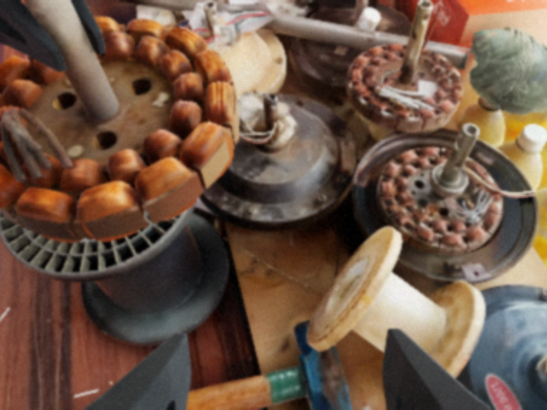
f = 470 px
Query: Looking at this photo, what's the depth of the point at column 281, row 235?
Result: It's about 53.6 cm away.
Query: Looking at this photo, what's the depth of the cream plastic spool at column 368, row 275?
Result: It's about 36.2 cm away.
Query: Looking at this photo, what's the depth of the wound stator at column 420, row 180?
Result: It's about 47.3 cm away.
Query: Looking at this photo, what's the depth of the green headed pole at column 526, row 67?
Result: It's about 50.8 cm away.
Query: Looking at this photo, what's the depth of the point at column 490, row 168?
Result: It's about 49.7 cm away.
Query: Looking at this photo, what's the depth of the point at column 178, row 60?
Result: It's about 22.8 cm away.
